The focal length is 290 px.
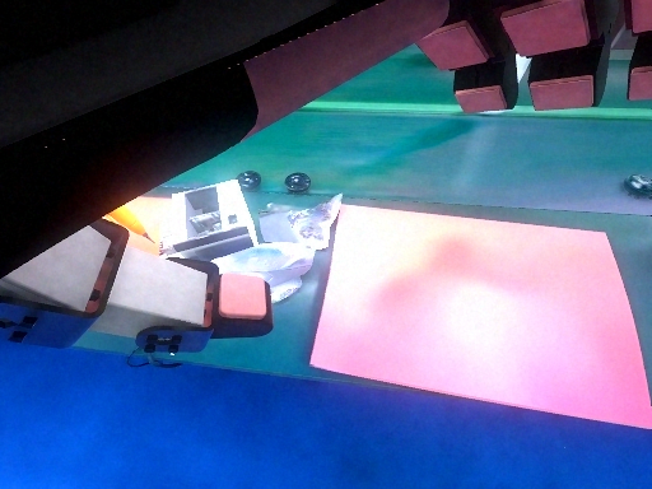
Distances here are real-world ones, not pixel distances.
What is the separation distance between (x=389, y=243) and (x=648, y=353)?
1.591 feet

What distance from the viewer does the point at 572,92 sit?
13.6 centimetres

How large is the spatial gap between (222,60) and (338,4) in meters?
0.044

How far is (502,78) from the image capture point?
14.9 cm

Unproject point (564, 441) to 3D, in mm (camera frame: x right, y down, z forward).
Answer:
(891, 734, 1082)

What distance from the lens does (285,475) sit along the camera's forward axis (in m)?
1.059

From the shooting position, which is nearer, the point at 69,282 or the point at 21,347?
the point at 69,282

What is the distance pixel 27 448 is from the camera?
114.2cm

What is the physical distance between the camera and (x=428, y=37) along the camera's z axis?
0.126 m

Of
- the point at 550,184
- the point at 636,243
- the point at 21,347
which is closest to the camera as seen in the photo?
the point at 636,243

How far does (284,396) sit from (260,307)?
1247 mm

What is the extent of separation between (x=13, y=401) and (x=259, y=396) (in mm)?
1062

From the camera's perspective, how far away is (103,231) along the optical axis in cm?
11.4

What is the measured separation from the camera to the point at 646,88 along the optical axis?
11.8 centimetres

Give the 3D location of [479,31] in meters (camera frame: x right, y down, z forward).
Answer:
(0.063, -0.088, 0.120)

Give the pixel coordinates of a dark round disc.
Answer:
(634, 185)

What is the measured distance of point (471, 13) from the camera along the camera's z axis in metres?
0.112
